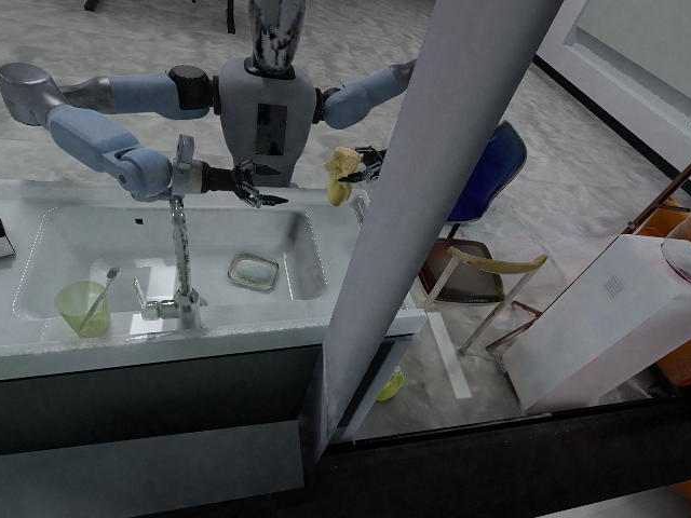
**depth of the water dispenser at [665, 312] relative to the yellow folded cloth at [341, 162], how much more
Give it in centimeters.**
The water dispenser at [665, 312] is farther from the camera than the yellow folded cloth at [341, 162] by 24.5 cm.

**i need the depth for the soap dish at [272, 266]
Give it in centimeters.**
The soap dish at [272, 266] is at a depth of 114.1 cm.

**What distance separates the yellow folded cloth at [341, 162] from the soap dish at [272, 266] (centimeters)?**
The segment joining the yellow folded cloth at [341, 162] and the soap dish at [272, 266] has a length of 38.4 cm.

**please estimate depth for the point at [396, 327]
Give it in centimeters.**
The point at [396, 327] appears at a camera distance of 90.1 cm.

